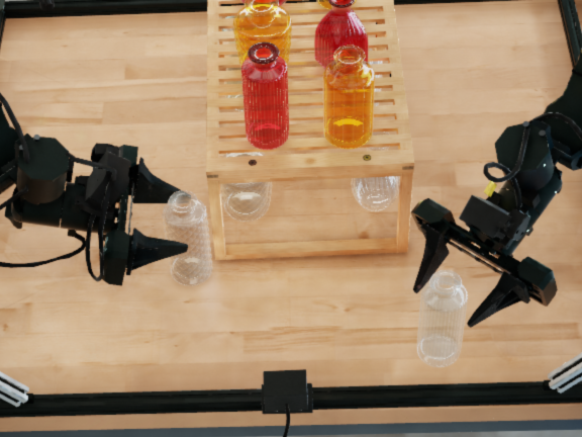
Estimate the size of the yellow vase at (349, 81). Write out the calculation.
Actual size ≈ 13.1 cm
Edges: (349, 44), (349, 149)
Apparent size = 149 - 44 = 105 px
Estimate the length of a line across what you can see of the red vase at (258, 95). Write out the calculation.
Actual size ≈ 5.3 cm
Edges: (242, 96), (287, 94)
Apparent size = sqrt((287 - 242)^2 + (96 - 94)^2) = 45 px
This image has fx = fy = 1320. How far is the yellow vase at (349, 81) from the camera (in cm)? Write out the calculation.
Depth = focal length * actual size / apparent size = 1320 * 13.1 / 105 = 164.7 cm
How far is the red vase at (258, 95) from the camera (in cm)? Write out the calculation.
Depth = focal length * actual size / apparent size = 1320 * 5.3 / 45 = 155.5 cm
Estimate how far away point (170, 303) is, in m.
1.679
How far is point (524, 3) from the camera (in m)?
2.019
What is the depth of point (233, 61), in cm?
171.3
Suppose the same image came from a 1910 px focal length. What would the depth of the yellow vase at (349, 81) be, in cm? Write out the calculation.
Depth = focal length * actual size / apparent size = 1910 * 13.1 / 105 = 238.3 cm
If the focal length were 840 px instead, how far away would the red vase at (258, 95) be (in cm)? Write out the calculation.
Depth = focal length * actual size / apparent size = 840 * 5.3 / 45 = 98.9 cm
